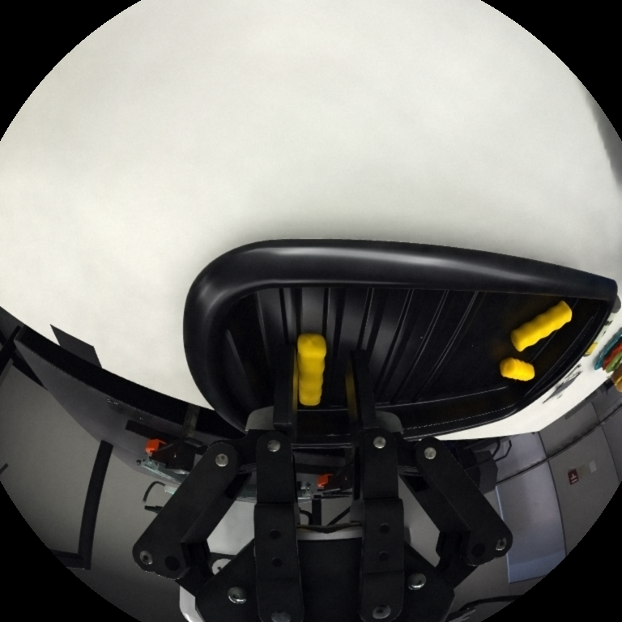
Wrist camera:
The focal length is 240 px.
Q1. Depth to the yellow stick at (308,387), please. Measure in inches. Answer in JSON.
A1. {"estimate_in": 4.7}

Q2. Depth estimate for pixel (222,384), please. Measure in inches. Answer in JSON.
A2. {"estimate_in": 3.9}

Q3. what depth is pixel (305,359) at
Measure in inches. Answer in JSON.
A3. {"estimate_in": 4.0}

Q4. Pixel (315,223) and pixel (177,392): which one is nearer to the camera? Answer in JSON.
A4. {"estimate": "pixel (315,223)"}

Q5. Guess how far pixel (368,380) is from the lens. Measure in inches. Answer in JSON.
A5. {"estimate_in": 3.7}

